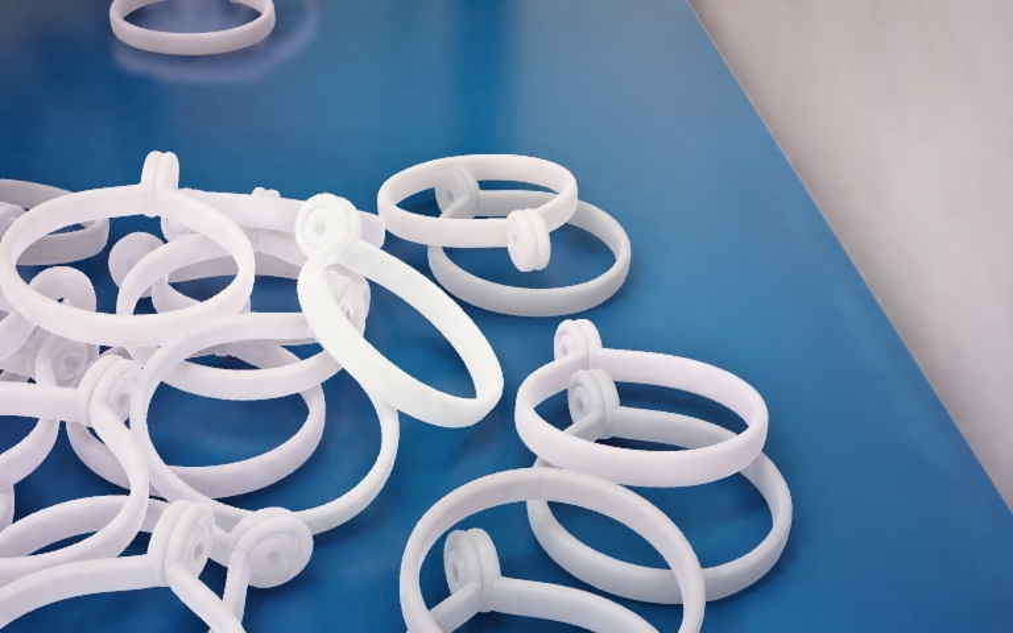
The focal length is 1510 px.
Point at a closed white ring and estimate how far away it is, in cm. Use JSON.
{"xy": [91, 330], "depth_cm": 25.8}
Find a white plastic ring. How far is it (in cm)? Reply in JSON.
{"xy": [678, 559], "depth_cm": 22.6}
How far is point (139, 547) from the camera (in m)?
0.244
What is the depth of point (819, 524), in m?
0.258
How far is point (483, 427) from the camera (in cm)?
27.8
